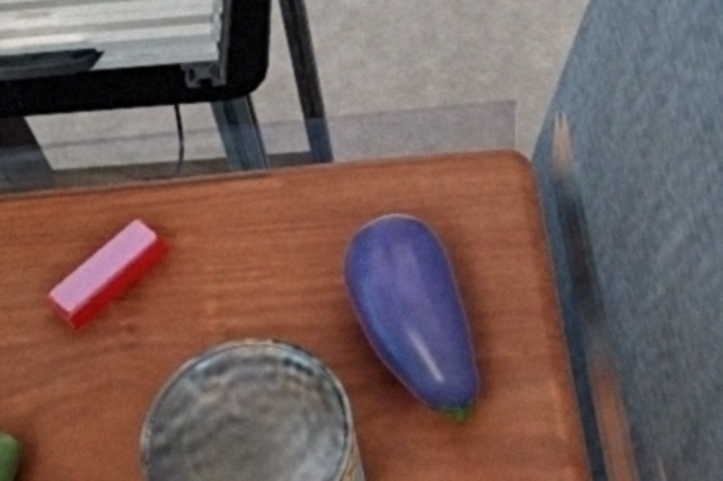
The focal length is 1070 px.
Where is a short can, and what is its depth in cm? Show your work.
Location: (261, 475)
Endpoints: (140, 444), (356, 444)
Apparent size = 356 − 140 = 216 px
Physical size ≈ 6.7 cm
Distance = focal length × physical size / apparent size = 1070 × 6.7 / 216 = 33.2 cm
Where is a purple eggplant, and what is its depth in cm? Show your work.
Location: (415, 275)
Endpoints: (378, 217), (443, 413)
Apparent size = √((443 − 378)² + (413 − 217)²) = 206 px
Physical size ≈ 7.2 cm
Distance = focal length × physical size / apparent size = 1070 × 7.2 / 206 = 37.4 cm
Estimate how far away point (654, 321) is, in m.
0.396
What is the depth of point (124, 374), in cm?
40.4
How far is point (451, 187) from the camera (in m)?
0.440
